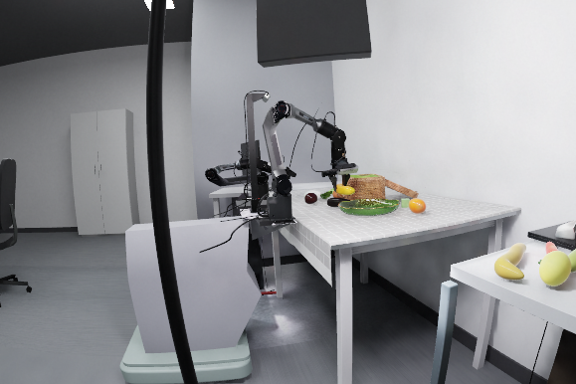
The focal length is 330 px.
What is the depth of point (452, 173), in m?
1.491
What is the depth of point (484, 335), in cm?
111.9
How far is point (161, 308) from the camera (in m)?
1.239
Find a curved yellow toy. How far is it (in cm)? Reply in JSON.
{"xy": [500, 267], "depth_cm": 53.0}
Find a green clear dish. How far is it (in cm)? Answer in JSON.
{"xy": [361, 205], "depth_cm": 135.6}
